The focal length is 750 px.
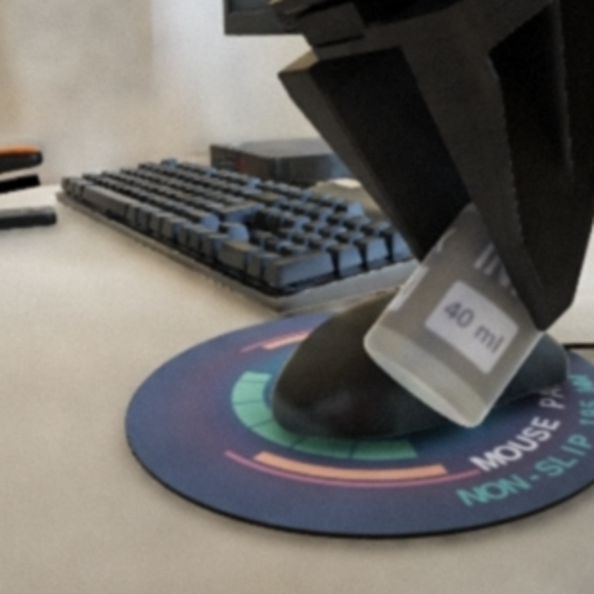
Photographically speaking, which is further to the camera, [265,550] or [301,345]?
[301,345]

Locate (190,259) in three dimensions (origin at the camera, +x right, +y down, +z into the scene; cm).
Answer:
(-6.6, -2.5, 48.5)

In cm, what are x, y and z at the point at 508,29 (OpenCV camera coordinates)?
(3.9, -4.9, 13.2)

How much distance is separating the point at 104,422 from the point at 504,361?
17.0 centimetres

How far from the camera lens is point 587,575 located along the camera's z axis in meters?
0.20

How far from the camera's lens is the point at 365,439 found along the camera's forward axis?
0.26 meters

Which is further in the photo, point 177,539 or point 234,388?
point 234,388

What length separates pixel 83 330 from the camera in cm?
39.5

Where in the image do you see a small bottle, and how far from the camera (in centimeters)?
[462, 370], 17.6 centimeters

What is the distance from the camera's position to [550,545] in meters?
0.21

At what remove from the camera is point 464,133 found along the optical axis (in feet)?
0.49

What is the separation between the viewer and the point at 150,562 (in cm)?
21.3

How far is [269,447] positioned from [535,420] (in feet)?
0.32

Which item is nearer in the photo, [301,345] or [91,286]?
[301,345]

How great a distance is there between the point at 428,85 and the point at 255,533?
0.14 meters

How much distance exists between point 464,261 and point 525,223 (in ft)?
0.07

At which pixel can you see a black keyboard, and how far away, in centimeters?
(227, 238), 47.3 centimeters

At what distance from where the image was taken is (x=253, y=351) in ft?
1.14

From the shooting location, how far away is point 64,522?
23.3cm
